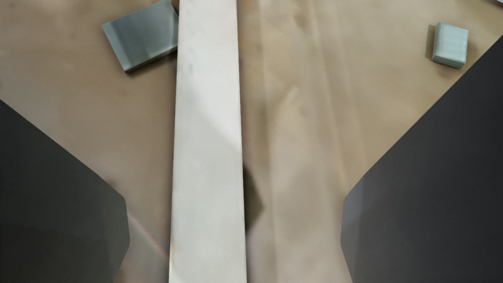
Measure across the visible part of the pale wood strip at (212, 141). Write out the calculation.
True size ≈ 2.1 cm
Edges: (174, 141), (241, 141)
Size in the image = 241 − 174 = 67 px
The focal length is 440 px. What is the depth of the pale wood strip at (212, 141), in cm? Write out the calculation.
Distance from the camera = focal length × true size ÷ size in the image = 440 × 2.1 ÷ 67 = 13.8 cm
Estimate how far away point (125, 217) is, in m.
0.10
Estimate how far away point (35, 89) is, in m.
0.15
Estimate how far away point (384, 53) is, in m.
0.16
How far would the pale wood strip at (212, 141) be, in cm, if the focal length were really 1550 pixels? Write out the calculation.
Distance from the camera = focal length × true size ÷ size in the image = 1550 × 2.1 ÷ 67 = 48.6 cm
